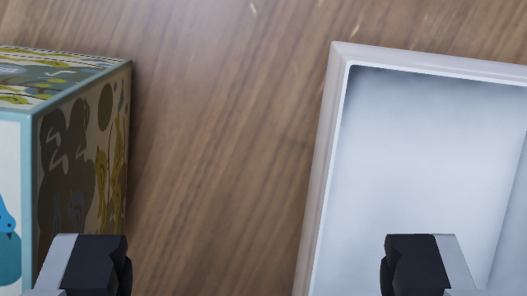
point (487, 12) left or right of hand = Right.
distance, fingertips to point (403, 84) = 19.1 centimeters.
end effector tip to point (511, 155) distance = 22.2 centimeters.
